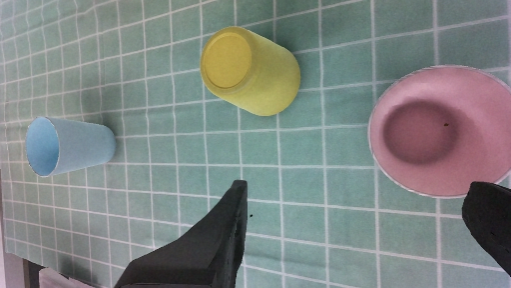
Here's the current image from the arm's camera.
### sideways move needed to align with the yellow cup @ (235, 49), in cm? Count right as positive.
-6.8

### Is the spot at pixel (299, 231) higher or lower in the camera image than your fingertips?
lower

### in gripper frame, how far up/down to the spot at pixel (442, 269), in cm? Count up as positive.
-11.2

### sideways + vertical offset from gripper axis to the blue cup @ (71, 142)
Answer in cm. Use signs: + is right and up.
(-28.0, -4.7)

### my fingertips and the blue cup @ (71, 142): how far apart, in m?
0.335

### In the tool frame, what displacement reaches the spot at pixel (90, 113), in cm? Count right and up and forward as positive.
(-31.8, -3.7, 27.7)

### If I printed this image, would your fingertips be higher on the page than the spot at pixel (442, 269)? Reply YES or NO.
YES

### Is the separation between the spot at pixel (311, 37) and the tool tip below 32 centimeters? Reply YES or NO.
YES

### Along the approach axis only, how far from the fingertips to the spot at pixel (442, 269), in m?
0.065

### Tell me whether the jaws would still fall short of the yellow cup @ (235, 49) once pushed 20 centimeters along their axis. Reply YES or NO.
NO

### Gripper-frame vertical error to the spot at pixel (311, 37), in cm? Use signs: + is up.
7.1

